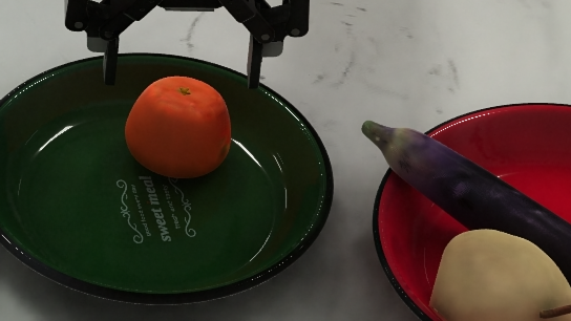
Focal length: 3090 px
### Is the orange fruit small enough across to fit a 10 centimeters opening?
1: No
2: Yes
2

